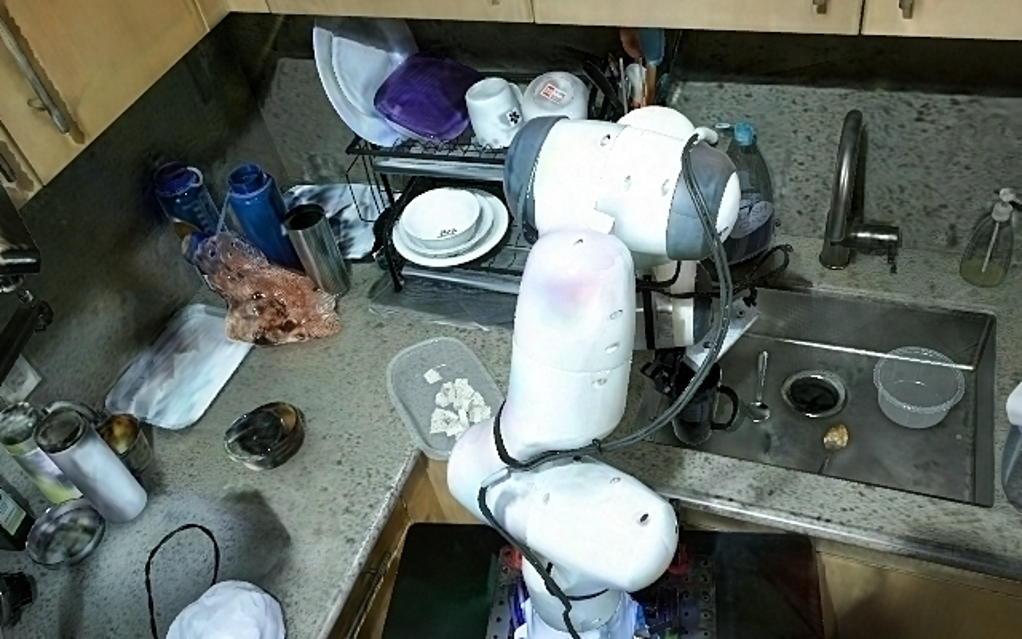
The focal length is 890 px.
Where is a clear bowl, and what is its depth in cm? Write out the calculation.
Position in the image: (909, 401)
Edge pixels: (919, 347), (919, 427)
Size in the image = 427 - 347 = 80 px
True size ~ 14.1 cm
Distance from the camera = focal length * true size / size in the image = 890 * 14.1 / 80 = 156.9 cm
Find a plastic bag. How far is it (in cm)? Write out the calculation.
Position in the image: (275, 302)
Edge pixels: (198, 260), (313, 340)
Size in the image = sqrt((313 - 198)**2 + (340 - 260)**2) = 140 px
True size ~ 25.5 cm
Distance from the camera = focal length * true size / size in the image = 890 * 25.5 / 140 = 162.1 cm
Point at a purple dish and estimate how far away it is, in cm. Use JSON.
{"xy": [427, 114], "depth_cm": 147.7}
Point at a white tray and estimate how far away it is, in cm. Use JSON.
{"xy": [182, 363], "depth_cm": 167.8}
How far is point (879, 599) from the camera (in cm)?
137.8
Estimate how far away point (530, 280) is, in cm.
76.0
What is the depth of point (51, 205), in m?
1.465
